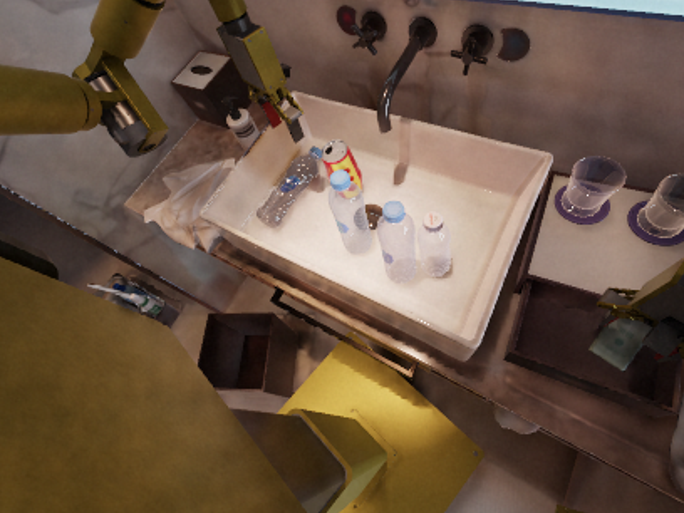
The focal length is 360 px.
Q: What's the camera's distance to the spot at column 619, row 230? Reply in plain English.
A: Close to 0.616 m.
Q: Say which is nearer to the lens: the black rail at column 277, row 299 or the dark tap handle at column 367, row 20. Reply in plain English.
A: The dark tap handle is nearer the lens.
Q: Which of the two, the clear cup at column 589, row 185 or the clear water bottle at column 295, row 176, is further from the camera? Reply in plain English.
A: The clear water bottle, by depth.
Q: From the camera, how far is the dark brown bin at column 225, row 362? Reply in plain English.
A: Looks like 1.408 m.
Q: Ranking the spot at column 513, row 379 and the spot at column 72, row 123 by distance from the camera, which comes out farther? Reply in plain English.
A: It would be the spot at column 513, row 379.
Q: Measured from the camera, is the spot at column 52, row 438 farther than the spot at column 416, row 505?
A: No.
Q: How far away from the viewer does the spot at column 203, row 71 sit? Reply in plain English.
A: 1.077 m.
Q: how far between the black rail at column 277, row 299 and the dark tap handle at column 367, row 20
Reply in plain English.
A: roughly 0.672 m
